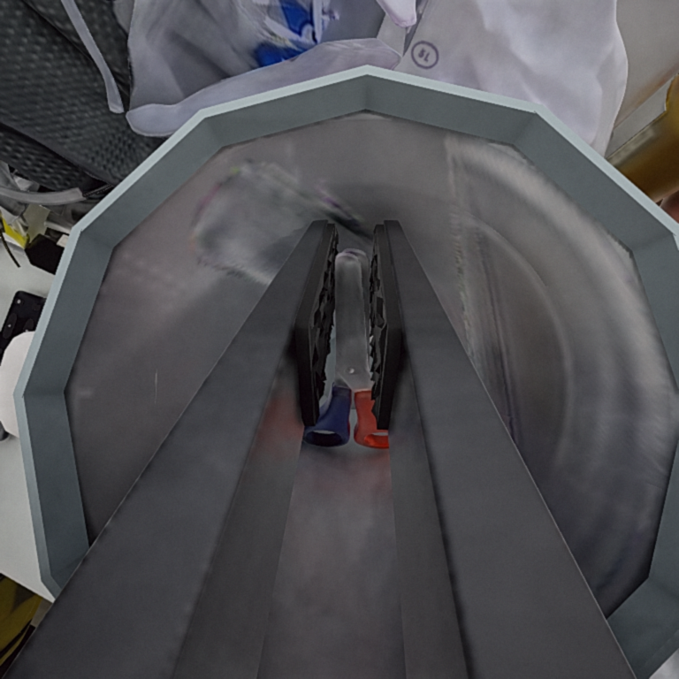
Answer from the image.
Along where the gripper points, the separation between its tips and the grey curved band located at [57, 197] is 0.13 m.
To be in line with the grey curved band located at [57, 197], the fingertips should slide 0.21 m to the left.
